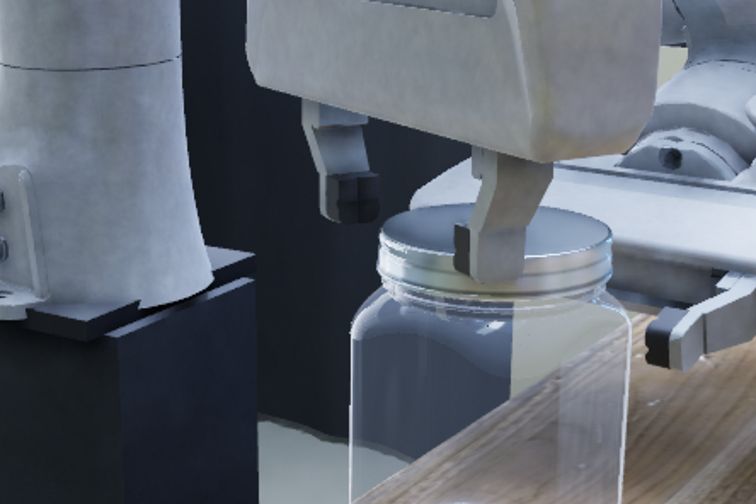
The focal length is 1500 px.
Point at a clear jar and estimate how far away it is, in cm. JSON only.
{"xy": [540, 477], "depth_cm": 51.4}
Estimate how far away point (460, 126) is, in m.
0.455
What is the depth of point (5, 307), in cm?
87.2
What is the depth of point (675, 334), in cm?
54.7
